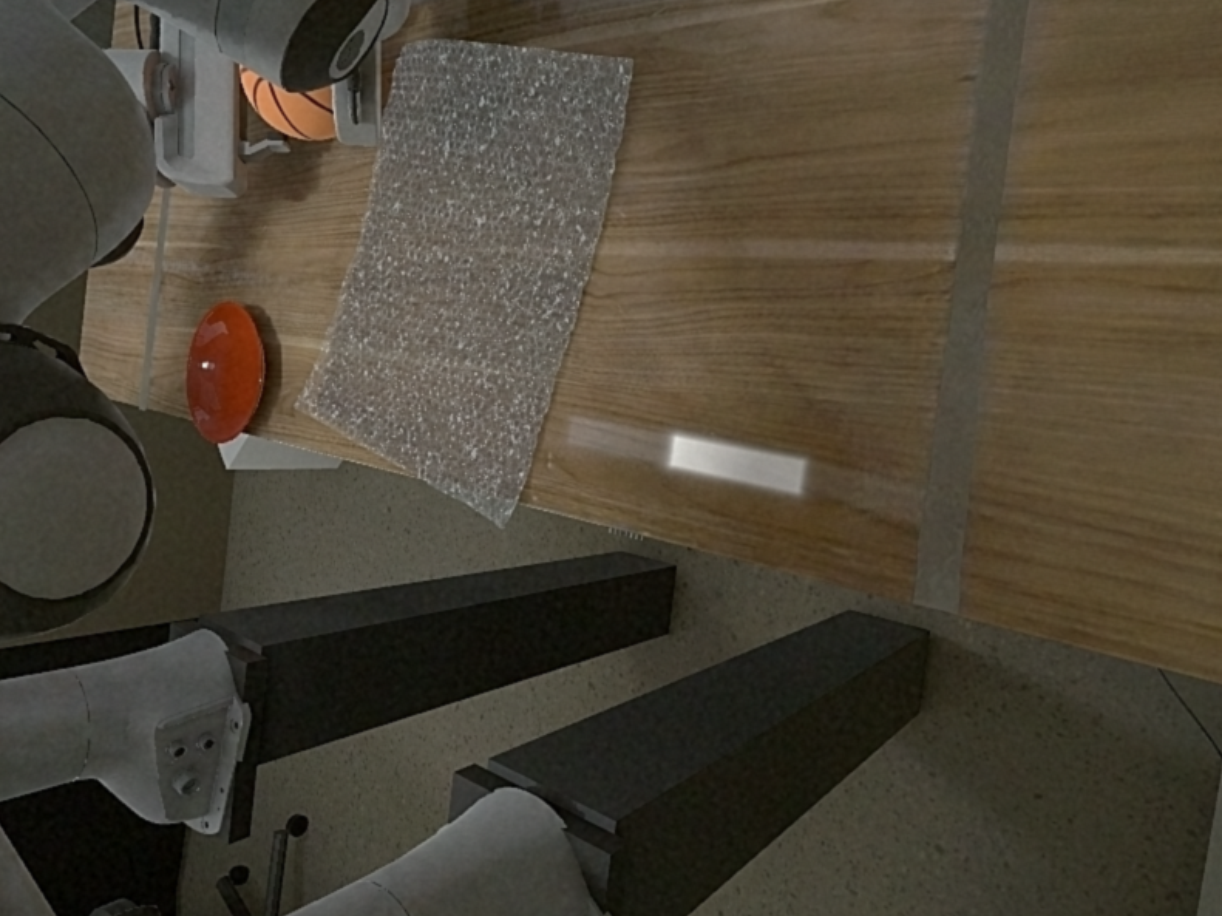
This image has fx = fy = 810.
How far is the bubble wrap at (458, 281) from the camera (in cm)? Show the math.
Real size: about 39.5 cm
Edges: (403, 469), (528, 48)
Apparent size = sqrt((528 - 403)^2 + (469 - 48)^2) = 439 px
Distance from the camera = focal length * real size / apparent size = 810 * 39.5 / 439 = 72.9 cm
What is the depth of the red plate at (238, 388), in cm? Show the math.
Real size: about 16.4 cm
Edges: (224, 301), (224, 443)
Apparent size = 443 - 301 = 142 px
Distance from the camera = focal length * real size / apparent size = 810 * 16.4 / 142 = 93.5 cm
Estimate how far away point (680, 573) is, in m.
1.624
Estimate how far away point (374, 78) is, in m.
0.667
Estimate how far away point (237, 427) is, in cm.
93.6
